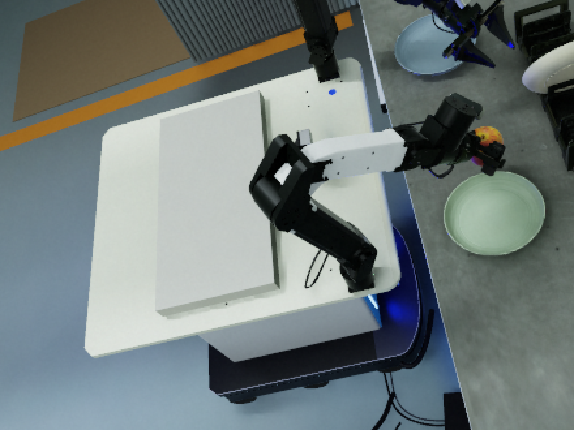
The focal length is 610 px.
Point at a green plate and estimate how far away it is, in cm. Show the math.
Location: (479, 201)
Opposite edges: (443, 213), (545, 213)
Size in pixels = 545 − 443 = 102 px
Actual size ≈ 19.7 cm
Depth = focal length × actual size ÷ size in pixels = 610 × 19.7 ÷ 102 = 117.8 cm
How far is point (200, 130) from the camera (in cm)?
152.2
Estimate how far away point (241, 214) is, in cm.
137.2
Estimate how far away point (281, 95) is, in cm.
155.2
